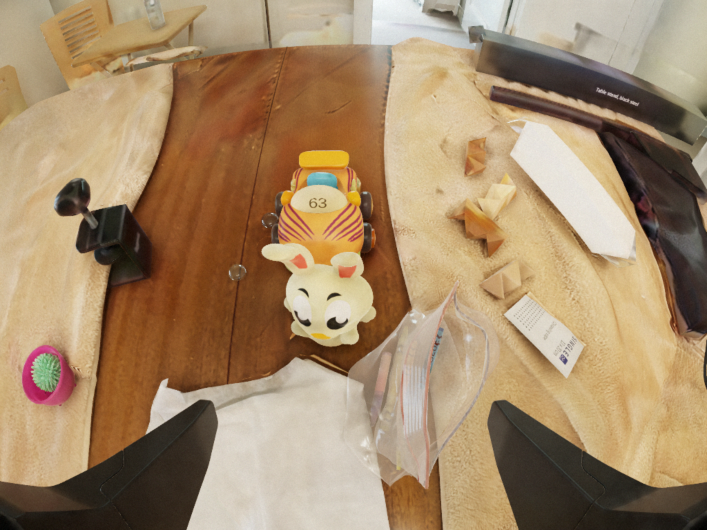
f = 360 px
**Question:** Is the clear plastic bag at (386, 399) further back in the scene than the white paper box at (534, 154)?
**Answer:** No.

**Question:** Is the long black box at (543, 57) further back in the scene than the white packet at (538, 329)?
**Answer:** Yes.

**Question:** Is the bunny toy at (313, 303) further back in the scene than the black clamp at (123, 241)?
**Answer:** No.

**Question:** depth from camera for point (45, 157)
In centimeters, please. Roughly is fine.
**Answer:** Roughly 44cm.

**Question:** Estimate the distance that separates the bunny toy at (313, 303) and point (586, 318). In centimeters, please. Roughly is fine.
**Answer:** Roughly 27cm.

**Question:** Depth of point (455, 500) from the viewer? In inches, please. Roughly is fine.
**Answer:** Roughly 9in.

